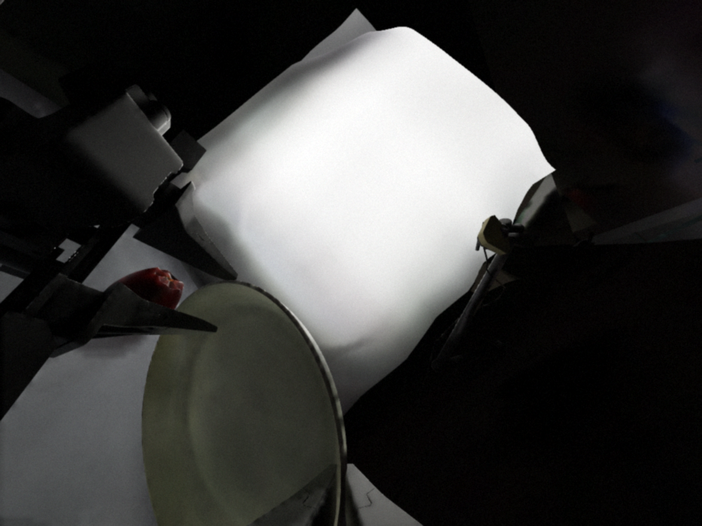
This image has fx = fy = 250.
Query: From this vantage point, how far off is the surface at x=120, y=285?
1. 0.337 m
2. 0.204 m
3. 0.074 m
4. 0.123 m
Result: 4. 0.123 m
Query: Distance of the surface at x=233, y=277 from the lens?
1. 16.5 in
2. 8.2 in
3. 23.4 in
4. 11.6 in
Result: 2. 8.2 in
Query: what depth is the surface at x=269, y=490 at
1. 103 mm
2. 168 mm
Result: 2. 168 mm
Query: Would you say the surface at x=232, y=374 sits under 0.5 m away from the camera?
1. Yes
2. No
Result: 1. Yes
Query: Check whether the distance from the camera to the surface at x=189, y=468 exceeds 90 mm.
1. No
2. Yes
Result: 2. Yes
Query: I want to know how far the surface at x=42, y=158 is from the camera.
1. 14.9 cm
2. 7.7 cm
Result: 2. 7.7 cm
